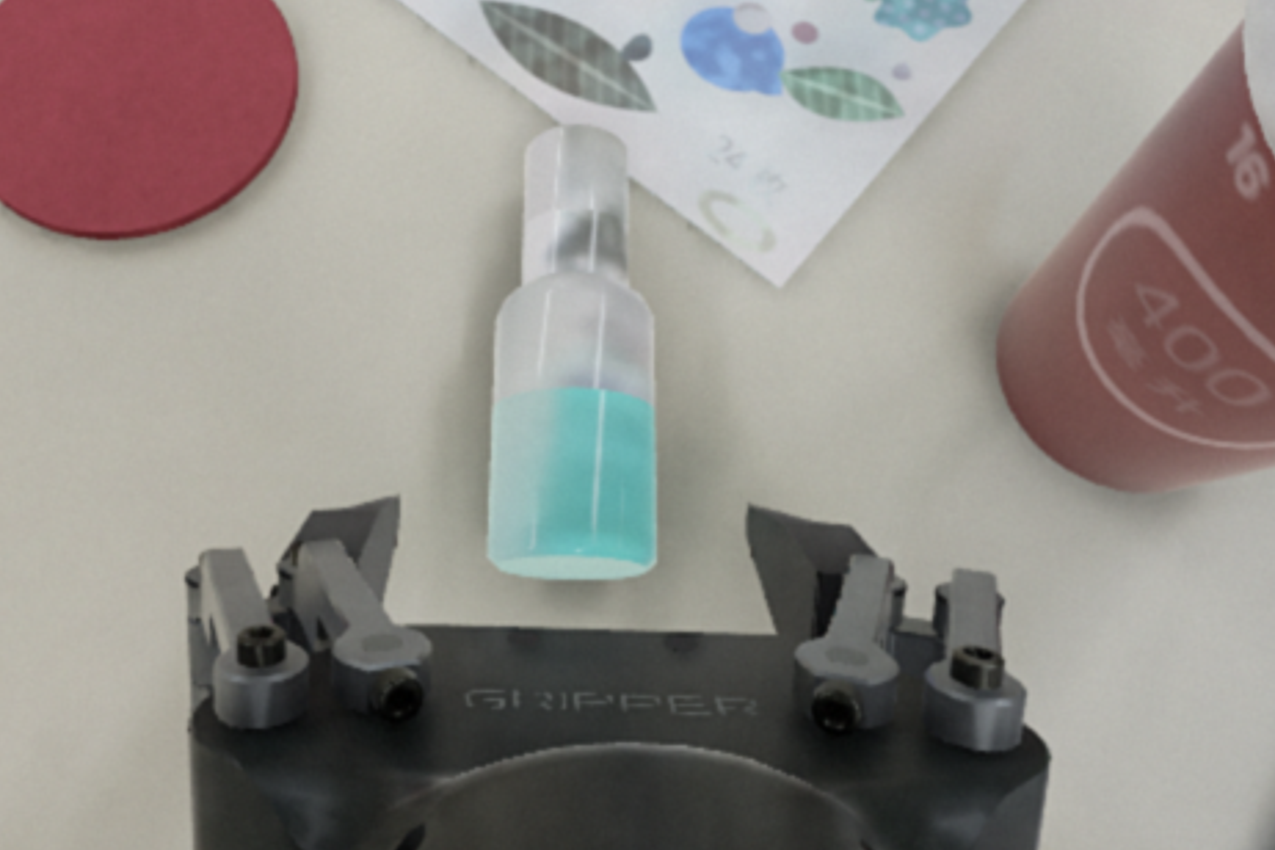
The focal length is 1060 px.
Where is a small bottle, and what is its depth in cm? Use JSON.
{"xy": [586, 522], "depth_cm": 21.3}
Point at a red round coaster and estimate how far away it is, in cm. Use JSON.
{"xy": [95, 117], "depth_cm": 28.2}
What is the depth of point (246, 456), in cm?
25.6
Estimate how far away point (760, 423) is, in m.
0.258
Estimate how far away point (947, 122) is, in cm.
28.5
